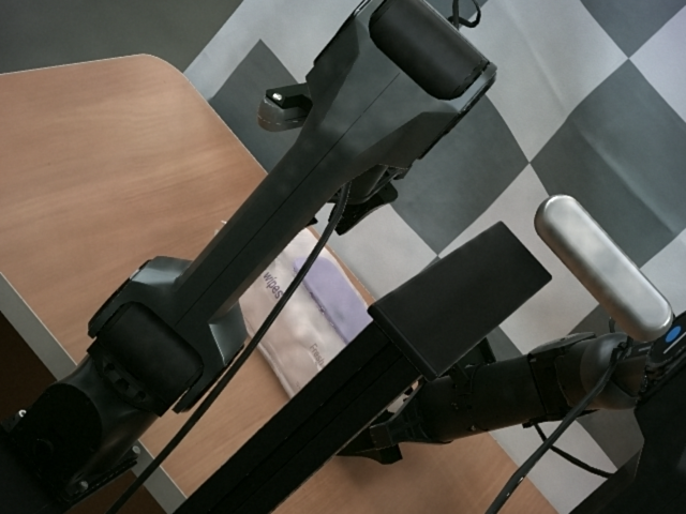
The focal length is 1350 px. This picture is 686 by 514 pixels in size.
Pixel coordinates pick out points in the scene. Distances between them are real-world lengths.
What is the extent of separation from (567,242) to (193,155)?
810 mm

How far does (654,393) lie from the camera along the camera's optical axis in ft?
2.83

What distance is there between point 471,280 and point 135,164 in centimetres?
78.1

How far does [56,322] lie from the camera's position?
1.11 metres

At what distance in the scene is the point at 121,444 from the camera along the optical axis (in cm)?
100.6

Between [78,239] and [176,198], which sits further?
[176,198]

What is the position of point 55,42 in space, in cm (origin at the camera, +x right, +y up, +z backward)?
(-61.1, 45.6, -286.0)

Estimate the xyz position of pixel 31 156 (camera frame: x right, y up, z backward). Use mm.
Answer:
(-286, 92, -1239)

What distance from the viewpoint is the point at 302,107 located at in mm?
1188

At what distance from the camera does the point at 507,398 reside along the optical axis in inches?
44.95

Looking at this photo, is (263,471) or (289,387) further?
(289,387)

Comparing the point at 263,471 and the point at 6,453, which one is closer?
the point at 263,471

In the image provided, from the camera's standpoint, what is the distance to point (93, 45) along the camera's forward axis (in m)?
2.96

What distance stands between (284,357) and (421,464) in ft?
0.61

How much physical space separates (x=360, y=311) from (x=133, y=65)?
39.9 cm

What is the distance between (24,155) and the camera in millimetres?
1233

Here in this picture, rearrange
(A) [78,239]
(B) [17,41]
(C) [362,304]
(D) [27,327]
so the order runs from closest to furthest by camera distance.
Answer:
(D) [27,327] → (A) [78,239] → (C) [362,304] → (B) [17,41]

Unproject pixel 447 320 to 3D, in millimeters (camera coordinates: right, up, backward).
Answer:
(45, -27, -575)

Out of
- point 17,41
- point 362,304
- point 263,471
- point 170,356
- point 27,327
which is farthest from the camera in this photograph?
point 17,41

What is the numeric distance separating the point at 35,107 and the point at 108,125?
0.284ft

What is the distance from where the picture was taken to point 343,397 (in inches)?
22.52

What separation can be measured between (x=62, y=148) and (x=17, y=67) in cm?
150.1

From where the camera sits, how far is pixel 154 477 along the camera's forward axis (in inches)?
42.61
